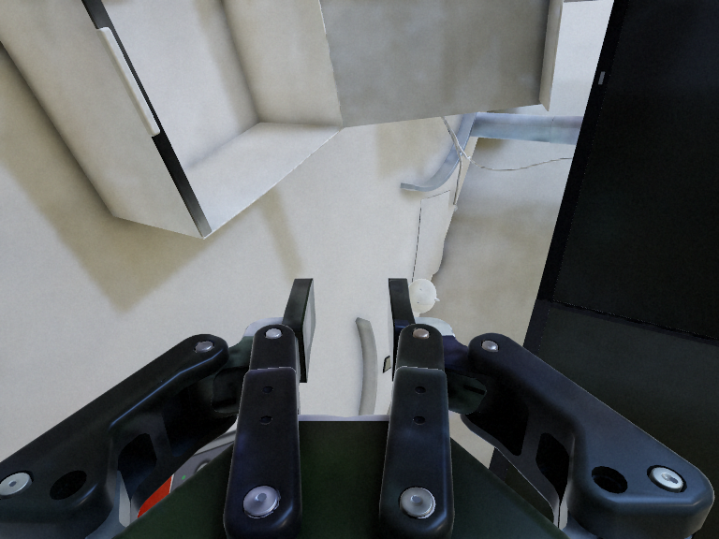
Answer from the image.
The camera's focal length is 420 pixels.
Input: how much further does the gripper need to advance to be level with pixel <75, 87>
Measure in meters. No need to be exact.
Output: 0.05 m.
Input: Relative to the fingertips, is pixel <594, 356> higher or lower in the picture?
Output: Lower.
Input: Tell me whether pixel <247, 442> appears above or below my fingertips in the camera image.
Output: Below.
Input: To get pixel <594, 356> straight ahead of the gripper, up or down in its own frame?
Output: Down.
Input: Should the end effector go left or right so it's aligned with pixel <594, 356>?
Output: Right.
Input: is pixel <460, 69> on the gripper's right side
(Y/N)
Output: Y.
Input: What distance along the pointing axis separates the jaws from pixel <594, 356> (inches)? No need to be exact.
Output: 10 in.
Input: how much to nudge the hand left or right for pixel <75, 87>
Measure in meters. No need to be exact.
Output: Left by 0.12 m.
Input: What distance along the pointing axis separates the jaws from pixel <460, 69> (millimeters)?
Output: 139 mm.
